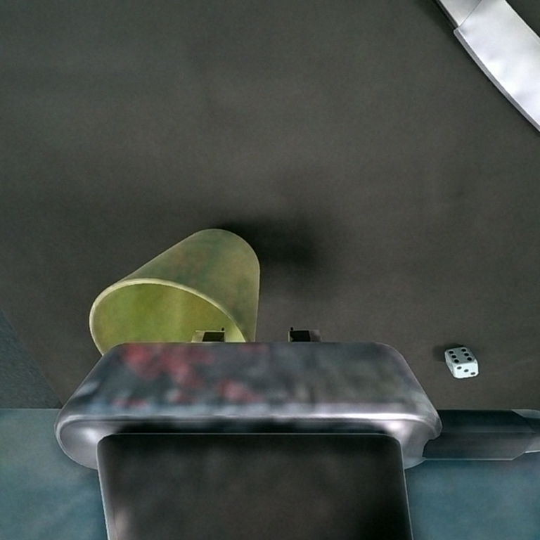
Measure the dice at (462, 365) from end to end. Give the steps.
Physical span ≈ 2.2 cm
Opposite edges: (459, 347), (464, 377)
Span in pixels = √((464 - 459)² + (377 - 347)²) = 30 px
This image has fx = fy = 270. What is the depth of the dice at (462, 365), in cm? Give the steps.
Depth = focal length · physical span / span in pixels = 270 · 2.2 / 30 = 19.8 cm
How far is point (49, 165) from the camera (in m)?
0.171
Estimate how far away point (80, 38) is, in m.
0.135
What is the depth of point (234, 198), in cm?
16.8
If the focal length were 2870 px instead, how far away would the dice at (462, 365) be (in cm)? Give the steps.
Depth = focal length · physical span / span in pixels = 2870 · 2.2 / 30 = 210.5 cm
